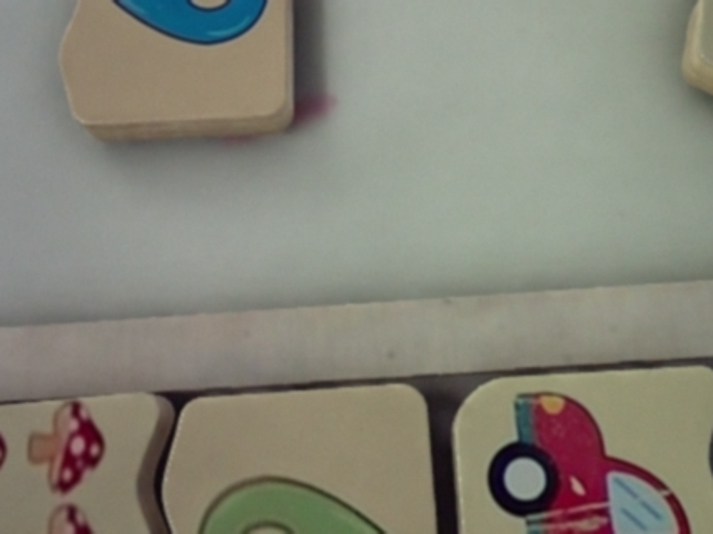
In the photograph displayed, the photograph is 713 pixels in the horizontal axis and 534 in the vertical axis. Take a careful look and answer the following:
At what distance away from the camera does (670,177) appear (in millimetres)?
97

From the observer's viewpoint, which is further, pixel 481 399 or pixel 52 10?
pixel 52 10

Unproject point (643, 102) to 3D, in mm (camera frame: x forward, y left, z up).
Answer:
(100, -36, 21)

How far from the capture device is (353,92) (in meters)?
0.102

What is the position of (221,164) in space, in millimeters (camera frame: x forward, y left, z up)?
(101, 17, 13)

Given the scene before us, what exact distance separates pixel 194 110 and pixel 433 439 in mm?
48

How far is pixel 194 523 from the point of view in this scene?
8.2 centimetres

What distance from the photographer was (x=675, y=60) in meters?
0.101

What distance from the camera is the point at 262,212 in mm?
99

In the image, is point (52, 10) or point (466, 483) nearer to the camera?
point (466, 483)

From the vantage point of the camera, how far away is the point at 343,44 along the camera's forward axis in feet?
0.340

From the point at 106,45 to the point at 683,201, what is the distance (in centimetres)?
7.3

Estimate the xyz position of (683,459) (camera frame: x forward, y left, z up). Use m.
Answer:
(0.081, -0.033, -0.020)

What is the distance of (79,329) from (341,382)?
0.100 feet

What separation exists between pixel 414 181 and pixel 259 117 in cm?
2.0

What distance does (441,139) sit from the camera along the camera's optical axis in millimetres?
100

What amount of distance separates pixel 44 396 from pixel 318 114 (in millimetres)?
47

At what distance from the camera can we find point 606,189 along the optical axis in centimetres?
9.7

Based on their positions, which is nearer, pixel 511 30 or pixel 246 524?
pixel 246 524

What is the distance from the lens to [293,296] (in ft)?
0.316

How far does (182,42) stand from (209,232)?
0.077 ft
